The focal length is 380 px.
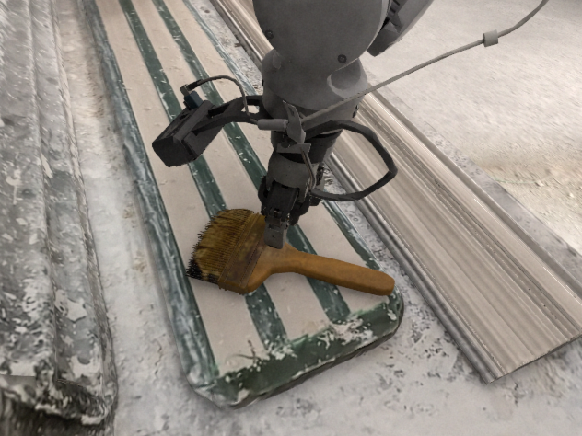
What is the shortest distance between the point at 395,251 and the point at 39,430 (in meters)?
0.365

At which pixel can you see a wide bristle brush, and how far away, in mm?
(222, 250), 407 mm

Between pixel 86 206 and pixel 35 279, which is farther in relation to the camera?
pixel 86 206

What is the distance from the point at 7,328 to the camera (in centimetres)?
28.3

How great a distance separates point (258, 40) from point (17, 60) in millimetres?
431

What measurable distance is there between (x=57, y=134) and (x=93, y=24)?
1.429 ft

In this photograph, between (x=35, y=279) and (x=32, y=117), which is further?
(x=32, y=117)

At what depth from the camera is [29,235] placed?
0.350 meters

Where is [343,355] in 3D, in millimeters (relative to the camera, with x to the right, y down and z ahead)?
(49, 130, 358)

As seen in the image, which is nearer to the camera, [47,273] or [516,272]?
[47,273]

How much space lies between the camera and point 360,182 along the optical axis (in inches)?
20.91

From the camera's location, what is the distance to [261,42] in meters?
0.798

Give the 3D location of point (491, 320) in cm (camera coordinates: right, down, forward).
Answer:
(20.6, 10.6, 38.2)

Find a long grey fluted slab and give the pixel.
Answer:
(31,198)

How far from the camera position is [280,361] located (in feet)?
1.139

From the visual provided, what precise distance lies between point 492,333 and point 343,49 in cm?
31.5

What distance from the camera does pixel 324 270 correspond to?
0.397 m

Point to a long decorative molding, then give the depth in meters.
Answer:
[506, 333], 0.375 meters

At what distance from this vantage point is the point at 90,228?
0.477 metres

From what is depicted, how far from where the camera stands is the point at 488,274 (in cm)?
41.2
